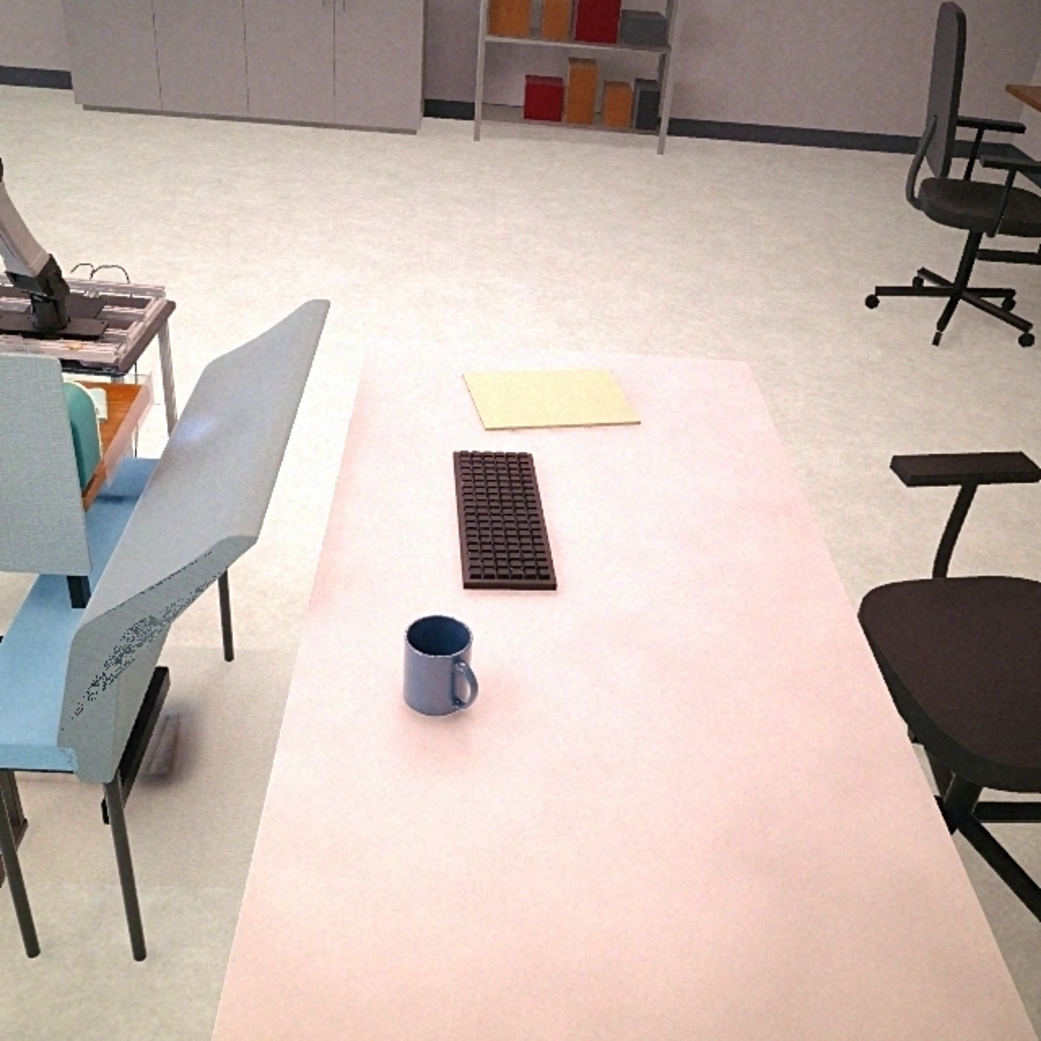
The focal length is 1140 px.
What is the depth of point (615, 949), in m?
1.093
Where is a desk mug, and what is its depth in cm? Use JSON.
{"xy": [444, 683], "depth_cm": 130.7}
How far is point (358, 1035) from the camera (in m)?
0.998
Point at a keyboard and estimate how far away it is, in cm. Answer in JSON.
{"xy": [501, 487], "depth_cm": 174.7}
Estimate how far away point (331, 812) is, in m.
1.207
